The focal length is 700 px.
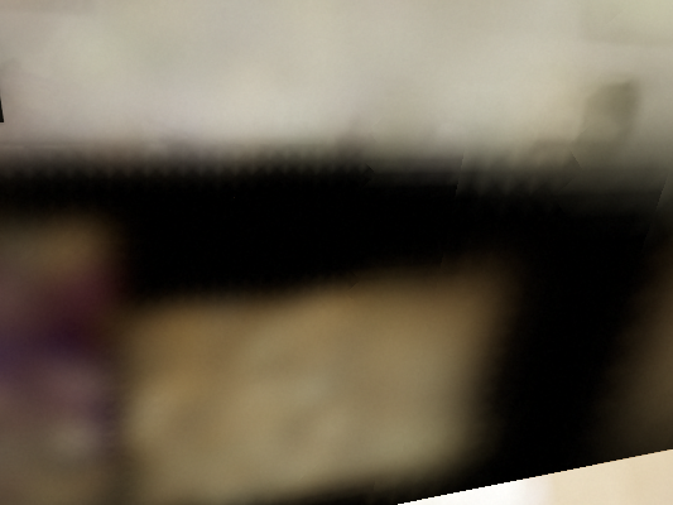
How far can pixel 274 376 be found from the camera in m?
1.564

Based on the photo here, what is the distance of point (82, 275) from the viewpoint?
1.300 m

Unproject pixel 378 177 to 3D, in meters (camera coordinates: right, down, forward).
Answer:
(0.084, -0.151, 1.409)

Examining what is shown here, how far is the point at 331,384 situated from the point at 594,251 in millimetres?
717

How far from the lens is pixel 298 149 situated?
132.3 cm

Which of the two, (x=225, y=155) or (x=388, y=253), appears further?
(x=388, y=253)

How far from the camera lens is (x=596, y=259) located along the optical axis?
1.727m

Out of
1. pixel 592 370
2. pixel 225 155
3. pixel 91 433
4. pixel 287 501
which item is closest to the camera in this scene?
pixel 225 155

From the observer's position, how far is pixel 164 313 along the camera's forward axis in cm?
139.5

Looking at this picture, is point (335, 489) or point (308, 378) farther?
point (335, 489)

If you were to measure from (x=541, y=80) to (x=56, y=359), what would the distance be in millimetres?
1111

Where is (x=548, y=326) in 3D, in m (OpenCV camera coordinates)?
(0.541, 0.188, 1.783)

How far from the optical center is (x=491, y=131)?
4.748ft

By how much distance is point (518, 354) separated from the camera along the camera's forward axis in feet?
5.889

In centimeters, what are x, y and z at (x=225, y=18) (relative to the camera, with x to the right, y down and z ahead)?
(-18.4, -38.8, 116.7)

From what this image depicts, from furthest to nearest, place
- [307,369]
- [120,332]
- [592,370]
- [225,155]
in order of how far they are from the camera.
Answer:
[592,370] → [307,369] → [120,332] → [225,155]

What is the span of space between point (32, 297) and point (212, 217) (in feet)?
1.167

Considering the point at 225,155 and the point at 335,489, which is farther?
the point at 335,489

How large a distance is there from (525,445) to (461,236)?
2.530ft

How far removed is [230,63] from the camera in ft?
3.953

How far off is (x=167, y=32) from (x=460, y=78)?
1.840 ft

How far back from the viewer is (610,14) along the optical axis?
4.619 feet

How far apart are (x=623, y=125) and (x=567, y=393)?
0.774 meters
